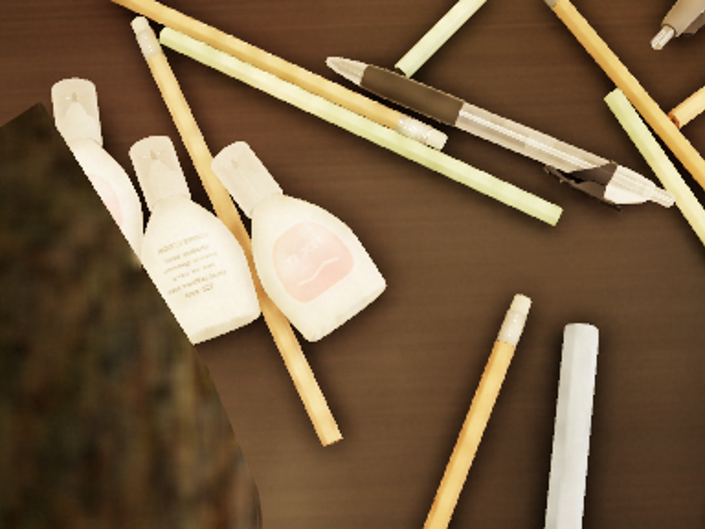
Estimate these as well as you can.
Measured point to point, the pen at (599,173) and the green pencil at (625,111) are 30 millimeters apart.
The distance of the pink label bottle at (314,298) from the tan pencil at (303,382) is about 31 millimeters.
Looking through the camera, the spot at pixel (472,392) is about 360 millimeters away.
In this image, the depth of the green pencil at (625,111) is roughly 382 millimeters.
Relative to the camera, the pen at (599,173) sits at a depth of 371 millimeters.
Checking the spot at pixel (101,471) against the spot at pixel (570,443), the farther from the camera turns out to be the spot at pixel (570,443).
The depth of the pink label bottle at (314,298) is 350 millimeters.
